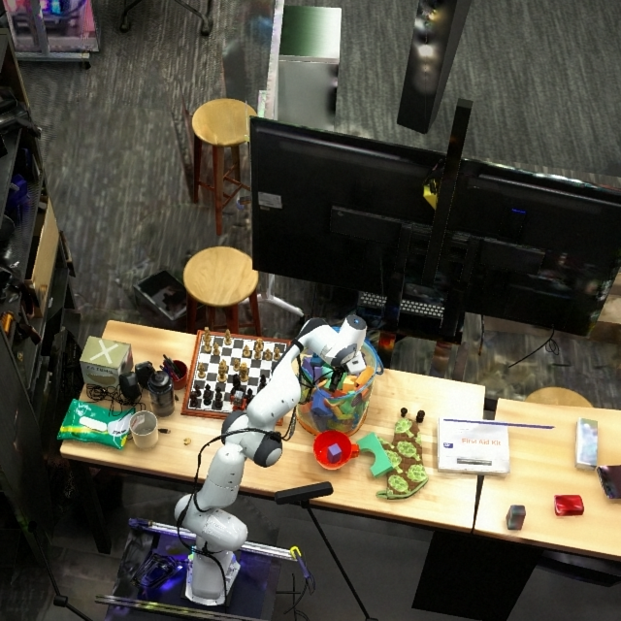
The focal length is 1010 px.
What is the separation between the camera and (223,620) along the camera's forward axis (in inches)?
133.62

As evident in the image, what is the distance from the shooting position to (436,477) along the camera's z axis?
11.906ft

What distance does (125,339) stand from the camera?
392.0 centimetres

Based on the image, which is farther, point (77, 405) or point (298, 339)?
point (77, 405)

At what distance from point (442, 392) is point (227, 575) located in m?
1.064

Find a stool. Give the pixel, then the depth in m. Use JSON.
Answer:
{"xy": [218, 278], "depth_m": 4.519}

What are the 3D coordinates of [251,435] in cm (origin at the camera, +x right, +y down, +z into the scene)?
(-18.1, 38.5, 311.3)

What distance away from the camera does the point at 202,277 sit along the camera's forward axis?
451.8 centimetres

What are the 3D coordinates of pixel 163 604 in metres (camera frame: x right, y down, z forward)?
(-0.498, 0.997, 3.413)

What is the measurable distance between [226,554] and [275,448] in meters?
0.524

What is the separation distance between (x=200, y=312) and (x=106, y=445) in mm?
1480

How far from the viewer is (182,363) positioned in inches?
148.43

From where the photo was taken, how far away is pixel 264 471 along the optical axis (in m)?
3.616

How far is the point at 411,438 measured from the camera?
145.06 inches

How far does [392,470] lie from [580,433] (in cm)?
71.9

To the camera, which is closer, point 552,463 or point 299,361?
point 299,361

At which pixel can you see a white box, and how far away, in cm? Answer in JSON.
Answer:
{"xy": [469, 453], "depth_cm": 362.4}

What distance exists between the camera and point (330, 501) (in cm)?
355.8
